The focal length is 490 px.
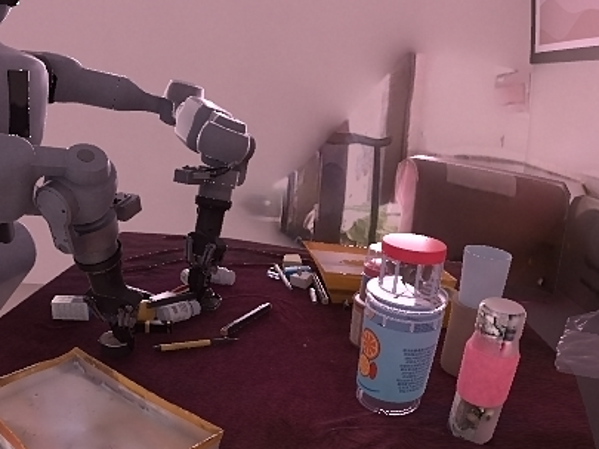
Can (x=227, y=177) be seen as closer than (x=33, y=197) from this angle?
No

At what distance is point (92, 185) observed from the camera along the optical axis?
0.54 m

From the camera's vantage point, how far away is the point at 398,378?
0.61 m

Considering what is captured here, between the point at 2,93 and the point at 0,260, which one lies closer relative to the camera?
the point at 2,93

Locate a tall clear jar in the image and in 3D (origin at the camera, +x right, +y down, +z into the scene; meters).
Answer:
[397, 337], at (0.123, 0.138, 0.592)

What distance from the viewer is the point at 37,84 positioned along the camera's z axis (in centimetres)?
88.5

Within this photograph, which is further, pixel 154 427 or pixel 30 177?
pixel 154 427

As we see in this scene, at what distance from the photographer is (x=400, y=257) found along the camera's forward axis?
58.6cm

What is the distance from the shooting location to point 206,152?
855 mm

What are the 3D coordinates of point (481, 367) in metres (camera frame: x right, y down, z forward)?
(0.220, 0.165, 0.543)

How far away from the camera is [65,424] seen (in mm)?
527

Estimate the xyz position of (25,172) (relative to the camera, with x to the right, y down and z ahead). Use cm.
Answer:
(-30.5, -6.4, 49.1)

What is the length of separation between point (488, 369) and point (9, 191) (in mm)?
595

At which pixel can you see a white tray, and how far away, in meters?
[80,440], 0.503 meters

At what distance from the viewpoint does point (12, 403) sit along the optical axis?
0.55 m

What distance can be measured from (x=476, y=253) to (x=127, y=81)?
0.86 metres

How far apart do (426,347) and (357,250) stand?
0.63 meters

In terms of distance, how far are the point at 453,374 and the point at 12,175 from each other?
0.69 meters

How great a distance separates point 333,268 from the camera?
3.983 ft
